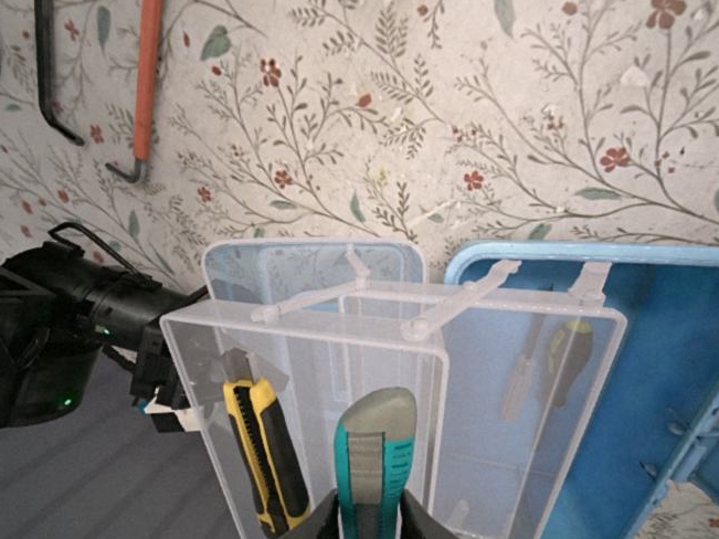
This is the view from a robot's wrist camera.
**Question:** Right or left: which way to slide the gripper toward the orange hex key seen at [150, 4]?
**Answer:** Left, judging by the image.

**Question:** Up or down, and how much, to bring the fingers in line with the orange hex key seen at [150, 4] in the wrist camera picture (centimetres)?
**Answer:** Target offset 33.1cm up.

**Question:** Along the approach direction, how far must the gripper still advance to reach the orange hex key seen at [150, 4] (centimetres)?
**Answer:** The orange hex key seen at [150, 4]: 5.5cm.

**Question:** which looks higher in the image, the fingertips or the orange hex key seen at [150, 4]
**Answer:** In the image, the orange hex key seen at [150, 4] appears higher than the fingertips.

